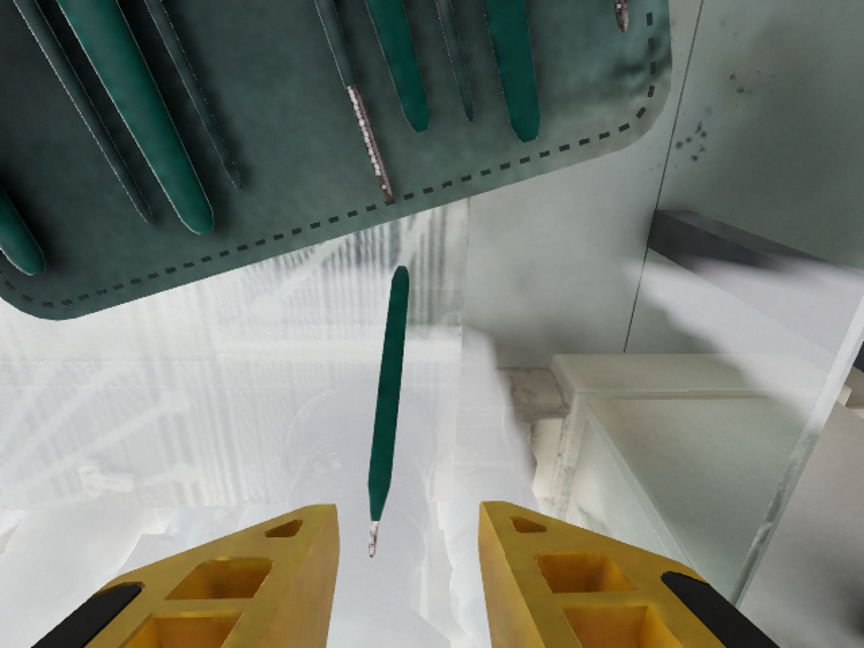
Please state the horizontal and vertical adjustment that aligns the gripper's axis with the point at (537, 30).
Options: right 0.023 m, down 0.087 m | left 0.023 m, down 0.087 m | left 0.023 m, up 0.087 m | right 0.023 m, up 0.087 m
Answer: right 0.023 m, up 0.087 m
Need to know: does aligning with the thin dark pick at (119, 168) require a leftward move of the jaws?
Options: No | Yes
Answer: Yes
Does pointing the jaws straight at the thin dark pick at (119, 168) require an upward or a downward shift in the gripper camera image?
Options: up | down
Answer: up
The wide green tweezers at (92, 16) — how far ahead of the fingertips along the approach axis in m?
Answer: 0.014 m
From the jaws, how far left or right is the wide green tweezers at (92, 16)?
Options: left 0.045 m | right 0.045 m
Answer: left 0.045 m
